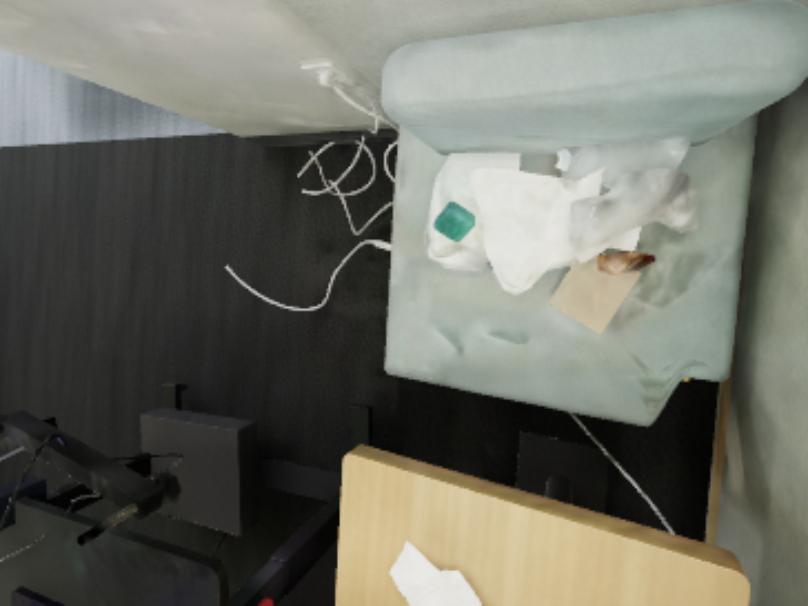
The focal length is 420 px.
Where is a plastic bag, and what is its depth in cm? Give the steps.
Pixel: (649, 187)
Opposite edges: (570, 228), (696, 190)
Size in pixels = √((696 − 570)² + (228 − 190)²) = 132 px
Actual size ≈ 19.8 cm
Distance from the camera = focal length × actual size / size in pixels = 420 × 19.8 / 132 = 63.0 cm
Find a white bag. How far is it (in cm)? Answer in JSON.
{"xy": [531, 247], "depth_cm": 71.0}
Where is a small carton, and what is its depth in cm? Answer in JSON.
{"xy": [584, 285], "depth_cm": 69.7}
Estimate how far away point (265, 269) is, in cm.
160.1
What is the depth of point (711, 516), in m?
0.834
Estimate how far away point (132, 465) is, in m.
1.517
